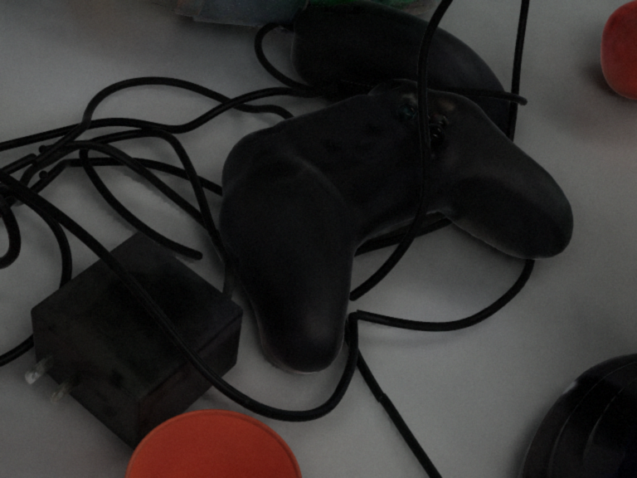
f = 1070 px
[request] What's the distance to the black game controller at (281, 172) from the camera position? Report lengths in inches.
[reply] about 16.8 inches
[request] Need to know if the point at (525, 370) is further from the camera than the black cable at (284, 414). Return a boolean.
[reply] true
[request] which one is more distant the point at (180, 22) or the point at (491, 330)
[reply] the point at (180, 22)
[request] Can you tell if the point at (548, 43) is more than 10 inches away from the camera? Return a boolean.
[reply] true
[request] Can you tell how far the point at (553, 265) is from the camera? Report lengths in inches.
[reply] about 19.3 inches
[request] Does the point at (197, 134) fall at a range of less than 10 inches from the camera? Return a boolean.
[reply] false
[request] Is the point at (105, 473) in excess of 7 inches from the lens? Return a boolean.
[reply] true
